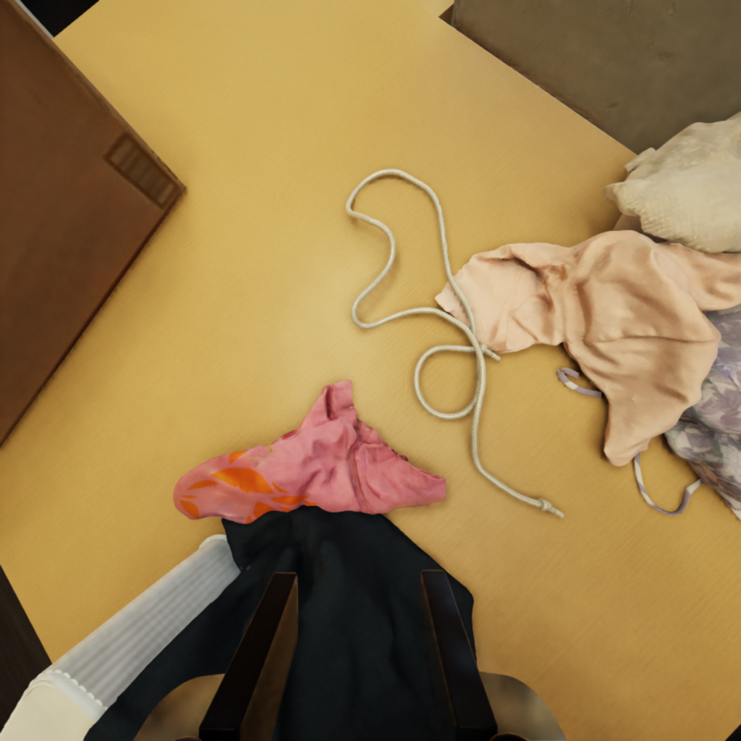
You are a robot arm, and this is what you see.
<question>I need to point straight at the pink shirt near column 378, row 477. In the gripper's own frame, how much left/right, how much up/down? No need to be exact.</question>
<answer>1 cm right, 4 cm down</answer>
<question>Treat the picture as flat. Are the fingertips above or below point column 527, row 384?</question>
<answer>below</answer>
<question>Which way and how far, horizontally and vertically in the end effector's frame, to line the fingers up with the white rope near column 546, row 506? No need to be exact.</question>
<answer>18 cm right, 7 cm down</answer>
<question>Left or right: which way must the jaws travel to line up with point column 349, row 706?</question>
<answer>left</answer>
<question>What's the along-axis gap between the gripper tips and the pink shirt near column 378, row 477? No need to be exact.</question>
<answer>19 cm</answer>
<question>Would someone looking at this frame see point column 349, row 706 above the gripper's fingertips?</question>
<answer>no</answer>
